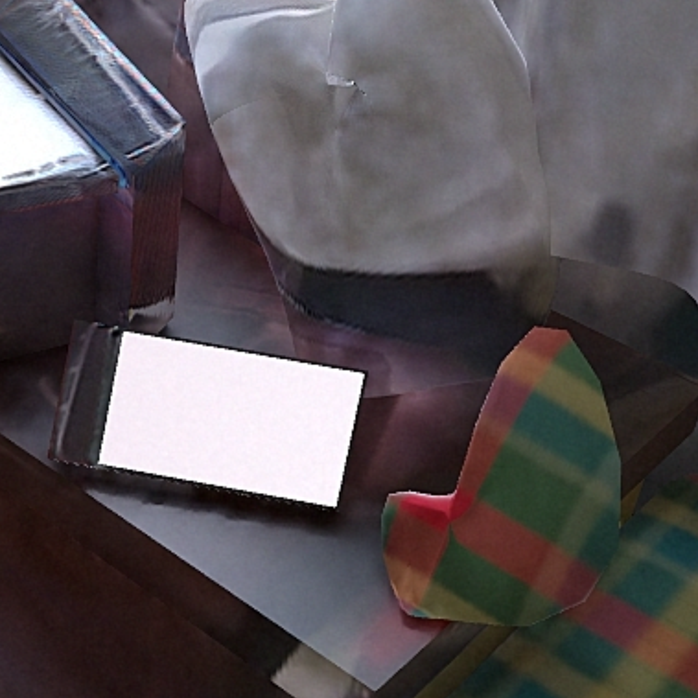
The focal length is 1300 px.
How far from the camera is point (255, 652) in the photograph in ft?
1.98

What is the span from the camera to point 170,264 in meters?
0.74

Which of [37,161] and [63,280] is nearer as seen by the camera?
[37,161]

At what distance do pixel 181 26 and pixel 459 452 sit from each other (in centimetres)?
37.0

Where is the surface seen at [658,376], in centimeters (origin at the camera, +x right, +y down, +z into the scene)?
(19.1, 1.7, 80.5)

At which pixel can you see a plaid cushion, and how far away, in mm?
[555, 518], 588 mm

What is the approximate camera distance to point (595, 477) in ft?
1.94

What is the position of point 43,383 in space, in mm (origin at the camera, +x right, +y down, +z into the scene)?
(-167, 19, 710)

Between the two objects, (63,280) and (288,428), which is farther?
(63,280)

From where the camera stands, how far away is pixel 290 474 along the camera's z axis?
2.105ft

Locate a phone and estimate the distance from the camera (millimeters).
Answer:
(314,420), 647 millimeters

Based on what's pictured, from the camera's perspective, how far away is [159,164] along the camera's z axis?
69.3cm

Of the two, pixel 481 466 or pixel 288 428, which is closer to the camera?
pixel 481 466

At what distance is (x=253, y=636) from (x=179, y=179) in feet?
0.86

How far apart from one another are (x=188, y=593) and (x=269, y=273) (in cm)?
28.1

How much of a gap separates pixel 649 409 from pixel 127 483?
0.32 metres

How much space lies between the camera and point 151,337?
65.1 cm

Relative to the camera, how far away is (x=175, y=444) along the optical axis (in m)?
0.64

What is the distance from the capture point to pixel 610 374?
0.80 meters
